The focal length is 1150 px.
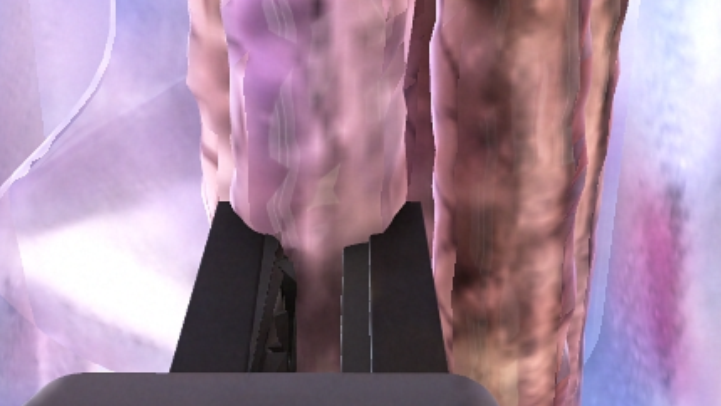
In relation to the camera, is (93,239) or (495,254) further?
(93,239)

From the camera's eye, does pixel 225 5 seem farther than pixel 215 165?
No

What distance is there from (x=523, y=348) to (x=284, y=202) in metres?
0.049

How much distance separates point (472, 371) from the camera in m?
0.164

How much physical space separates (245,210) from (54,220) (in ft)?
0.220

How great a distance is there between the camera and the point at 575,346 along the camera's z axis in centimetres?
18.7

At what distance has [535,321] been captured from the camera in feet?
0.524

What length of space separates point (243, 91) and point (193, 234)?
67mm

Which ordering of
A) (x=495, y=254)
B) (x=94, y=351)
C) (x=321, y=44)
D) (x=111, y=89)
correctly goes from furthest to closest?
1. (x=94, y=351)
2. (x=111, y=89)
3. (x=495, y=254)
4. (x=321, y=44)

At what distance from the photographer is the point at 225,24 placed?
12.4cm

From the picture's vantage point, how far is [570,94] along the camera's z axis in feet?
0.481

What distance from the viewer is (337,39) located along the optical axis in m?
0.120

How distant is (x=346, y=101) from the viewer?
0.405ft

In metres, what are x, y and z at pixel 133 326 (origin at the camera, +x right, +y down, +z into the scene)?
(-0.039, 0.021, 0.199)

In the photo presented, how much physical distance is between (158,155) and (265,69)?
62mm

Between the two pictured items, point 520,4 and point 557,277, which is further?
point 557,277

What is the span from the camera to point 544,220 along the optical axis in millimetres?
153

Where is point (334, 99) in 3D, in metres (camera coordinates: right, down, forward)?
(-0.003, -0.011, 0.123)

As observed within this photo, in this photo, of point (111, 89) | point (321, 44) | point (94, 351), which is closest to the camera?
point (321, 44)

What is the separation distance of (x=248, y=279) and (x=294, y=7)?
1.17 inches

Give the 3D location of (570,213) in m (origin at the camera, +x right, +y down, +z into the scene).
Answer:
(0.029, 0.001, 0.157)

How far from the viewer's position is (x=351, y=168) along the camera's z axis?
127 millimetres

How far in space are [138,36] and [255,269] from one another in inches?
2.36
